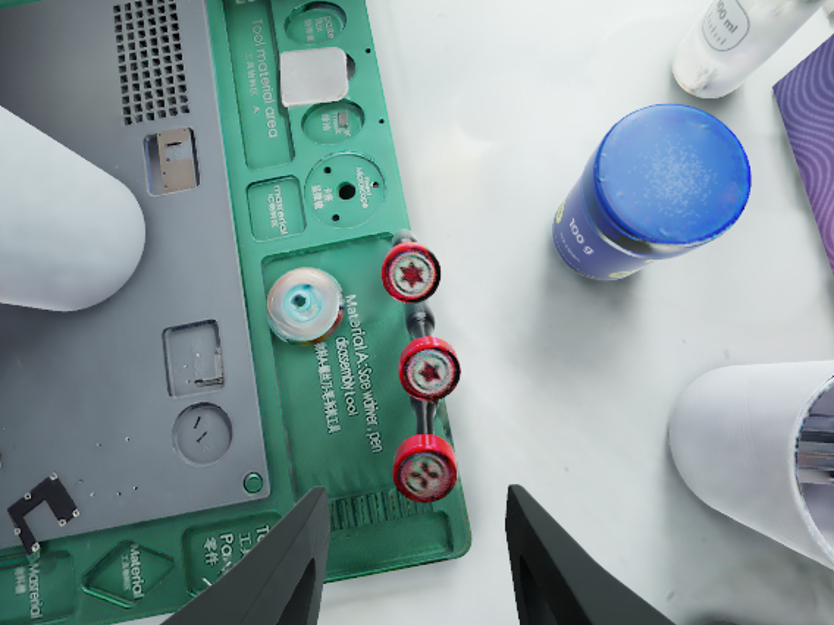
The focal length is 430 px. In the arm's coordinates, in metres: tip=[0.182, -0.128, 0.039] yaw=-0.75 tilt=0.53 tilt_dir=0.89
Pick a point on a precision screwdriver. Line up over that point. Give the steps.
Precision screwdriver: at (433, 480)
Where the gripper would land: (420, 485)
Offset right in the picture ≈ 0.004 m
Offset up in the picture ≈ 0.002 m
Picture right, in the arm's axes = (cos(yaw), sin(yaw)) = (cos(-0.75), sin(-0.75)) = (0.732, -0.682)
Picture up, in the arm's axes = (-sin(yaw), cos(yaw)) = (0.682, 0.732)
Move = offset right × picture right + offset up × picture up = 0.004 × (0.732, -0.682) + 0.002 × (0.682, 0.732) = (0.004, -0.001) m
New position = tip + move = (0.182, -0.128) + (0.004, -0.001) = (0.186, -0.129) m
Distance to move = √(0.004² + (-0.001)²) = 0.004 m
Lined up before moving (within 0.02 m)? 0.004 < 0.02, so yes
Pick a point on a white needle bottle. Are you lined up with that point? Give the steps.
White needle bottle: at (709, 59)
Where the gripper would land: (420, 485)
Offset right in the picture ≈ 0.160 m
Offset up in the picture ≈ 0.205 m
Picture right, in the arm's axes = (cos(yaw), sin(yaw)) = (cos(-0.75), sin(-0.75)) = (0.732, -0.682)
Picture up, in the arm's axes = (-sin(yaw), cos(yaw)) = (0.682, 0.732)
Move = offset right × picture right + offset up × picture up = 0.160 × (0.732, -0.682) + 0.205 × (0.682, 0.732) = (0.257, 0.041) m
New position = tip + move = (0.182, -0.128) + (0.257, 0.041) = (0.439, -0.087) m
Distance to move = √(0.257² + 0.041²) = 0.260 m
Lined up (within 0.02 m)? 0.260 ≥ 0.02, so no
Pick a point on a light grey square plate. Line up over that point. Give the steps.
Light grey square plate: at (319, 66)
Where the gripper would land: (420, 485)
Offset right in the picture ≈ -0.062 m
Offset up in the picture ≈ 0.213 m
Picture right, in the arm's axes = (cos(yaw), sin(yaw)) = (cos(-0.75), sin(-0.75)) = (0.732, -0.682)
Picture up, in the arm's axes = (-sin(yaw), cos(yaw)) = (0.682, 0.732)
Move = offset right × picture right + offset up × picture up = -0.062 × (0.732, -0.682) + 0.213 × (0.682, 0.732) = (0.100, 0.198) m
New position = tip + move = (0.182, -0.128) + (0.100, 0.198) = (0.282, 0.070) m
Distance to move = √(0.100² + 0.198²) = 0.222 m
Lined up before moving (within 0.02 m)? 0.222 ≥ 0.02, so no
